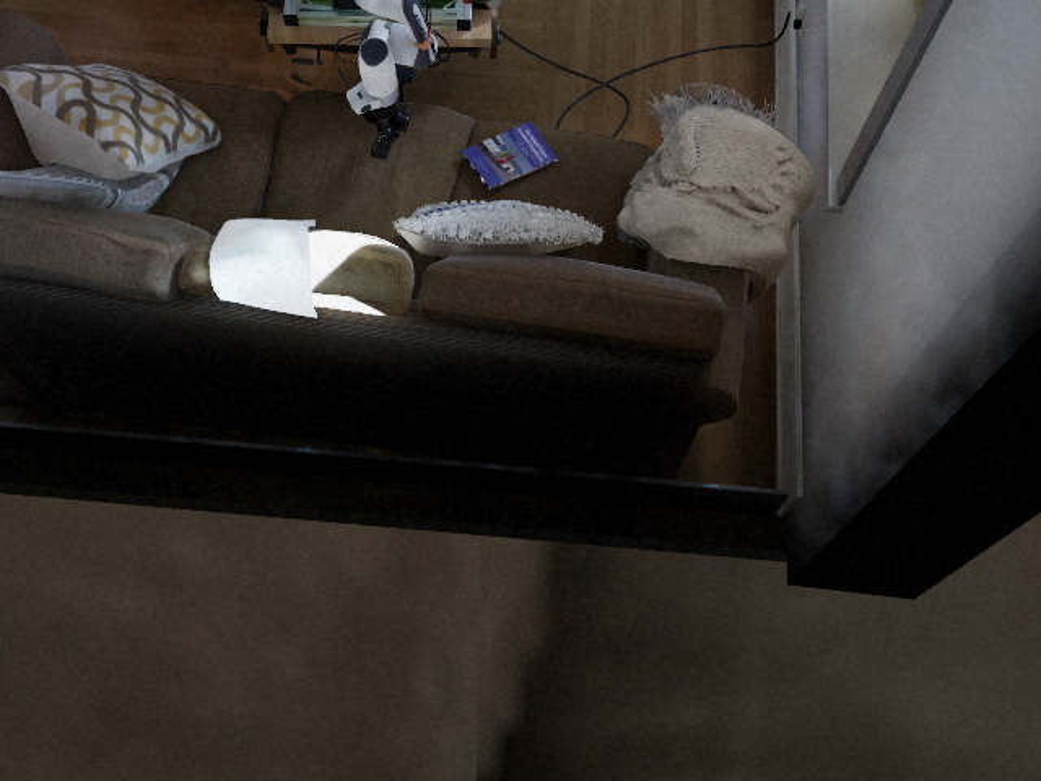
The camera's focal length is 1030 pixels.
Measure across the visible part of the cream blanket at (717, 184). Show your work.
Actual span ≈ 43.8 cm
Edges: (650, 156), (798, 219)
Span in pixels = √((798 − 650)² + (219 − 156)²) = 161 px
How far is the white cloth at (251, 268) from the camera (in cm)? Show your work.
Actual span ≈ 22.9 cm
Edges: (210, 268), (310, 268)
Span in pixels = 310 − 210 = 100 px
Distance = focal length × actual span / span in pixels = 1030 × 22.9 / 100 = 235.9 cm
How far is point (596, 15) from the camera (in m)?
3.868
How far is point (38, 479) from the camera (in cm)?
297.1
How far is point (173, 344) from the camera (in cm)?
252.3
